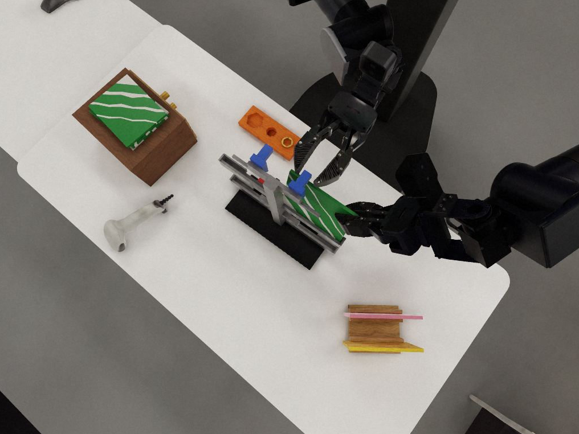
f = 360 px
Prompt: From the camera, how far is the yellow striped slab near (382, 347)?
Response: That's 752 millimetres.

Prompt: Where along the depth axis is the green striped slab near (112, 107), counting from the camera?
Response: It's 865 millimetres away.

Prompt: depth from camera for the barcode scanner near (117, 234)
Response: That's 863 millimetres.

